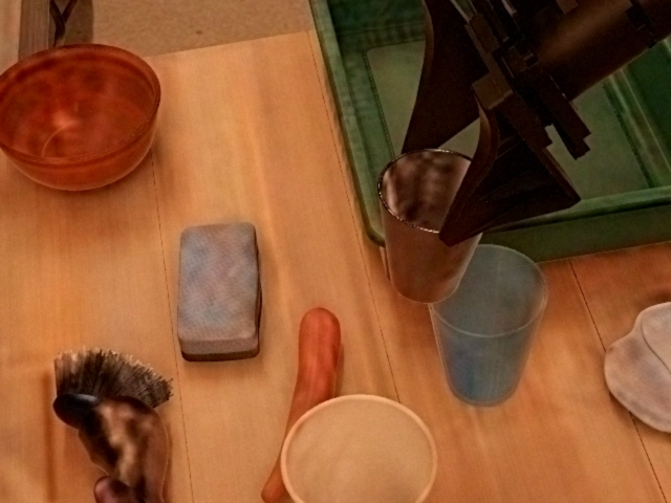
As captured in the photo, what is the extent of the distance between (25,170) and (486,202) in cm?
46.0

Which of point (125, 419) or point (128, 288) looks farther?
point (128, 288)

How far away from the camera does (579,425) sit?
3.024 ft

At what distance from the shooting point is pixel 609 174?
107.2cm

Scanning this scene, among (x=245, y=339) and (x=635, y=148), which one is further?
(x=635, y=148)

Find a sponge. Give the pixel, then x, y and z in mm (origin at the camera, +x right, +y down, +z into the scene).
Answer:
(228, 300), at (-77, 35, 977)

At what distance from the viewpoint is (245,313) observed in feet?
3.175

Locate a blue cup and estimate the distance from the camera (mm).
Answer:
(471, 320), 946 mm

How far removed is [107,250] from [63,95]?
0.168 meters

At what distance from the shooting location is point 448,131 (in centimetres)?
79.9

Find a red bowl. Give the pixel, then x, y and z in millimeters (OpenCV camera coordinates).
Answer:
(45, 116), at (-244, -113, 1139)

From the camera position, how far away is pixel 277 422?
3.071ft

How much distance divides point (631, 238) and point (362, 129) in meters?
0.246

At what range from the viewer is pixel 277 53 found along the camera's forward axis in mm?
1199

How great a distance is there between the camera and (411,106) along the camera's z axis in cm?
113.7

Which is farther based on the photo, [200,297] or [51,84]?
[51,84]

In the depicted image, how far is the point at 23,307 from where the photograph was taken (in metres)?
1.017

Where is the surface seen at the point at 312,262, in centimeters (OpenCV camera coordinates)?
(-1.7, 0.8, 103.3)

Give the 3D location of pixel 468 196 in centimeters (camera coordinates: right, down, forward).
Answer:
(7.1, -3.0, 72.9)

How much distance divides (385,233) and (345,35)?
44.6 centimetres
